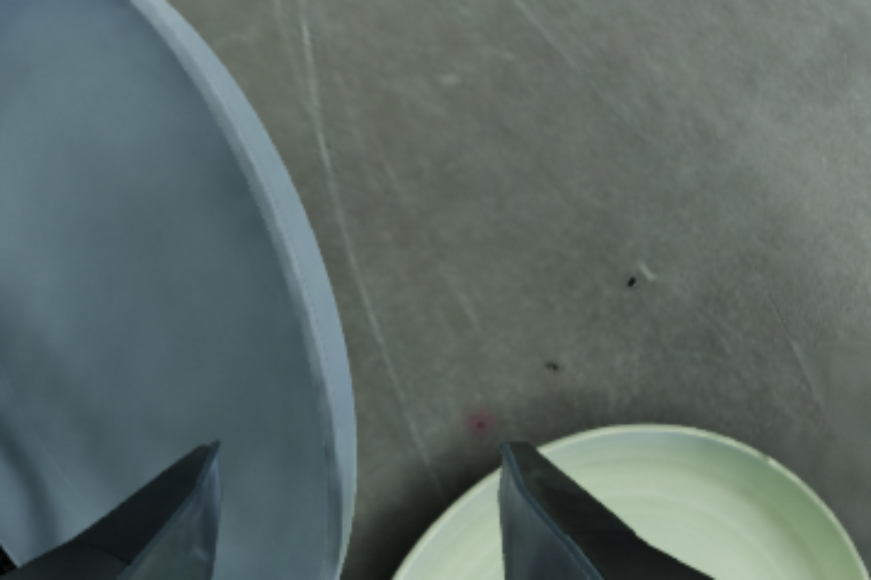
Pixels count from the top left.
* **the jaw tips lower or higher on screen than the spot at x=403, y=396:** Lower
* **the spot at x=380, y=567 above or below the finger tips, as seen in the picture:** Below
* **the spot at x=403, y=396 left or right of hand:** Right
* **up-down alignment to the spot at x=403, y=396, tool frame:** Down by 6 centimetres
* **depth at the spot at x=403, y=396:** 28 centimetres
